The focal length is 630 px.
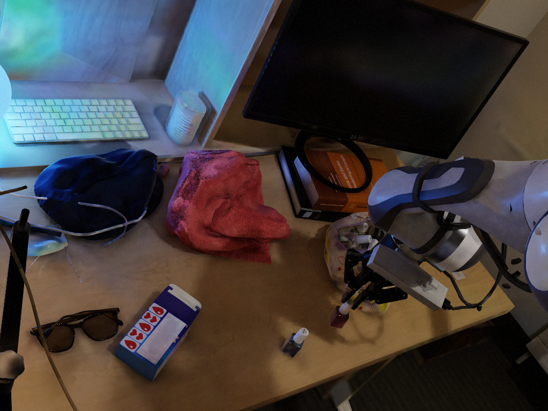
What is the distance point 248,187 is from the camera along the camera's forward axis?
1244mm

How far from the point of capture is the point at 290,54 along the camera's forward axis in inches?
47.95

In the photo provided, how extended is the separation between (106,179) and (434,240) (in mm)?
605

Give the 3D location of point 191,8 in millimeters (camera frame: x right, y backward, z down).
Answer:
(-178, -1366, -426)

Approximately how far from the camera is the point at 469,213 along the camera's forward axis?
726 millimetres

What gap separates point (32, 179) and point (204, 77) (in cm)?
42.3

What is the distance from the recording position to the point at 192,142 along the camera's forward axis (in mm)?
1398

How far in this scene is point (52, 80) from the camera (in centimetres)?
133.1

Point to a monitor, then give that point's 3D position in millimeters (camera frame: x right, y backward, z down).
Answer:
(313, 71), at (79, -1258, -267)

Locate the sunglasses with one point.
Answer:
(101,321)

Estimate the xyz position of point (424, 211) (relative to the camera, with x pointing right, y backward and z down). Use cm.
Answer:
(19.2, -80.7, 0.7)

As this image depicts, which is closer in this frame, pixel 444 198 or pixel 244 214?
pixel 444 198

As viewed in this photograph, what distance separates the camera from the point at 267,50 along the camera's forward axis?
5.174ft

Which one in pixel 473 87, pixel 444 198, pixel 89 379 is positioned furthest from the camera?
pixel 473 87

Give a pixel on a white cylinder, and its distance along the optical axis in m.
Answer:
(179, 131), 1.348 m

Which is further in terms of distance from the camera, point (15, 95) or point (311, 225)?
point (311, 225)

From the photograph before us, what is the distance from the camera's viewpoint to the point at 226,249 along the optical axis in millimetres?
1201

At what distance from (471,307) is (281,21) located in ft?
2.768

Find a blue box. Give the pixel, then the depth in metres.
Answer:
(147,350), 0.971 metres

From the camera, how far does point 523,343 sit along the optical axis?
2.560 m

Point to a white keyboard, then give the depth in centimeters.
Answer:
(43, 118), 123.5 centimeters

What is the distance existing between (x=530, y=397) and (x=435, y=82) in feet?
5.354

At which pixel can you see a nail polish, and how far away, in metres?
(362,240), 1.322 metres
